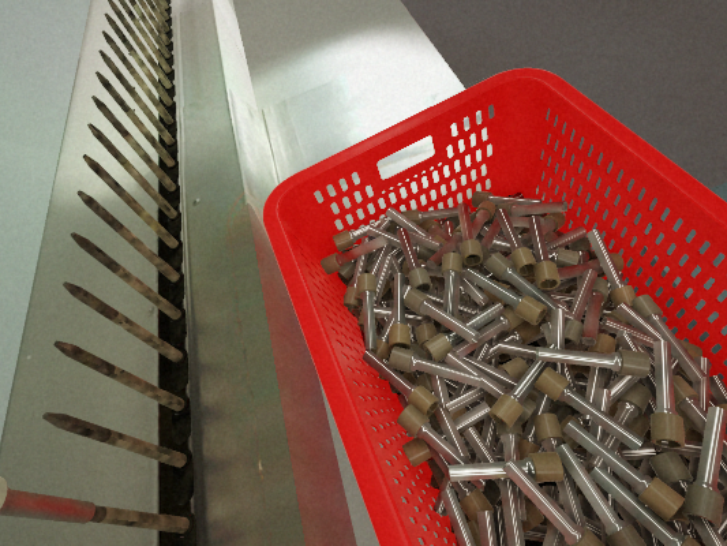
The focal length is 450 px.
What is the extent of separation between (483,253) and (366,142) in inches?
7.14

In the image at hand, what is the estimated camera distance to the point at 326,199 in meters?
0.533

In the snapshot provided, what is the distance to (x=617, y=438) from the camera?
1.212ft

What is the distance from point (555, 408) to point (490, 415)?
0.059 metres

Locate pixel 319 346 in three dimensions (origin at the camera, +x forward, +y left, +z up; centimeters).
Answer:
(38.9, 3.8, -6.3)

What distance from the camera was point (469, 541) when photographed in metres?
0.350

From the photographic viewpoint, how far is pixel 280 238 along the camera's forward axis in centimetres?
46.8

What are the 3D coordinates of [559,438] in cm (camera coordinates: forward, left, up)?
(38.5, -16.5, -14.0)

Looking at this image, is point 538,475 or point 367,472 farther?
point 538,475

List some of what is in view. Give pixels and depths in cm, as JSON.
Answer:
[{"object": "tube", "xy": [400, 329], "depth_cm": 45.1}, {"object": "pin rack", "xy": [165, 19], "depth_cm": 88.4}]

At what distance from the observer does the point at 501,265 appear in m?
0.462

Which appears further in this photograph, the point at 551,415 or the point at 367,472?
the point at 551,415

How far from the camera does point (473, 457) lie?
1.345 ft

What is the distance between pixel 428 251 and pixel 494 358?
145mm

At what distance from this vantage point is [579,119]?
1.520 ft

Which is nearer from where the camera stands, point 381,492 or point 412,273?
point 381,492

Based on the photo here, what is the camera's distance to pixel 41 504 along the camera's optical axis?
23.9 cm

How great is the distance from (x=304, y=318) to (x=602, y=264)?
12.18 inches
